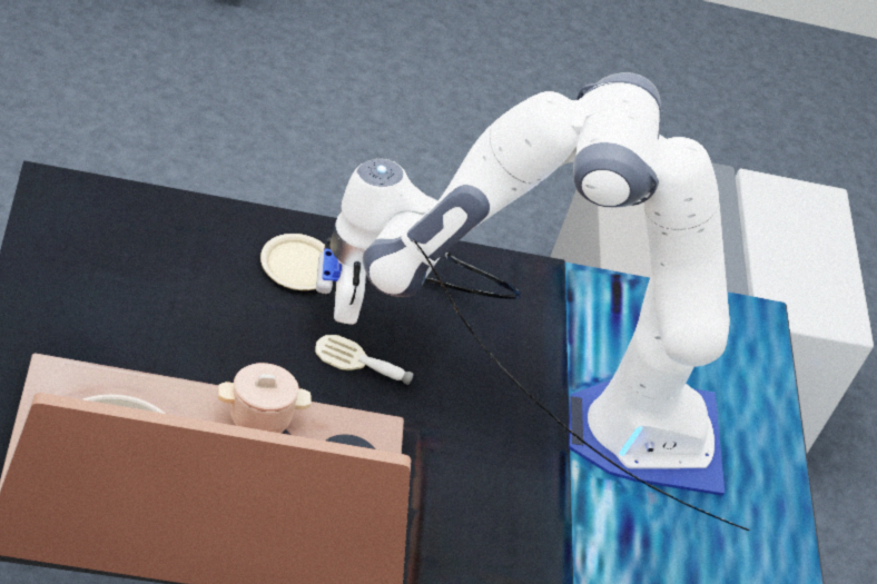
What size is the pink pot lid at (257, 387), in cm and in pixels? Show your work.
Physical span ≈ 9.8 cm
Endpoints: (233, 387), (297, 387)
Span in pixels = 297 - 233 = 64 px
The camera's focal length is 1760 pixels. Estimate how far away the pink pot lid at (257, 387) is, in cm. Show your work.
Depth = focal length · physical span / span in pixels = 1760 · 9.8 / 64 = 269.5 cm
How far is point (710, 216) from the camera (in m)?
2.554
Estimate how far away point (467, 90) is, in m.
4.577
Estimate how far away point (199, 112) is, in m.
4.260
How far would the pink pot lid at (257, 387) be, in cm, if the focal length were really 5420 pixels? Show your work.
Depth = focal length · physical span / span in pixels = 5420 · 9.8 / 64 = 829.9 cm
